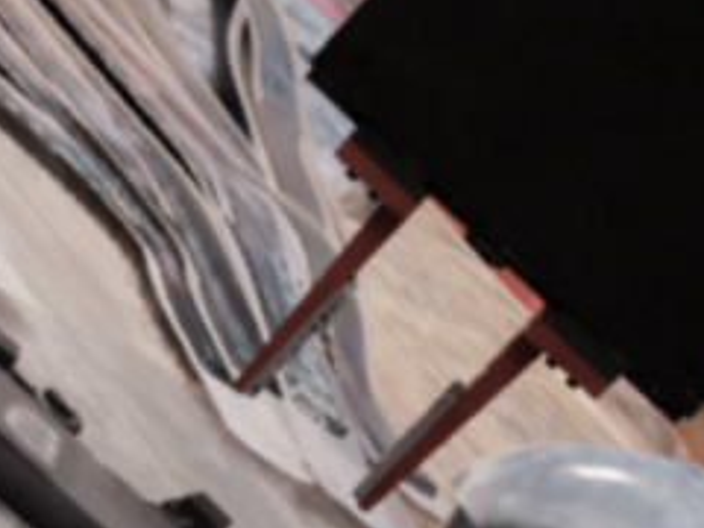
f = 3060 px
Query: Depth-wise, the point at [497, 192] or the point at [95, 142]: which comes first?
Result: point at [497, 192]
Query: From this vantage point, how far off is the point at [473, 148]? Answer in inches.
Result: 31.9
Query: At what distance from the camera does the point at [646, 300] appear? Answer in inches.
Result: 31.8
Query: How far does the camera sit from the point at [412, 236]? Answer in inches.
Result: 61.1
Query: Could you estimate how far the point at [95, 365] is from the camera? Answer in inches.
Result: 36.0
